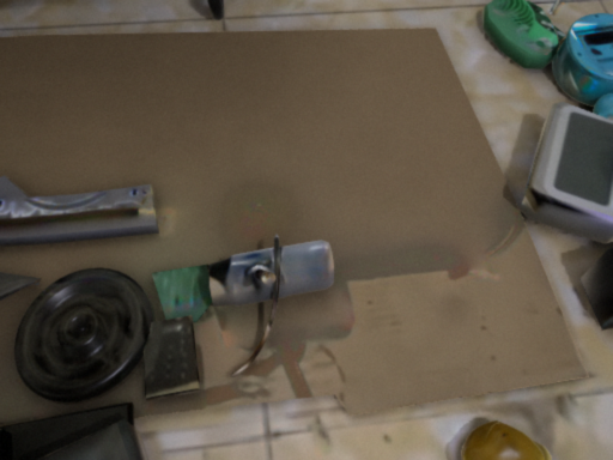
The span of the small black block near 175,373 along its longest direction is 6.4 cm.
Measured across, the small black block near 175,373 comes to 4.4 cm.
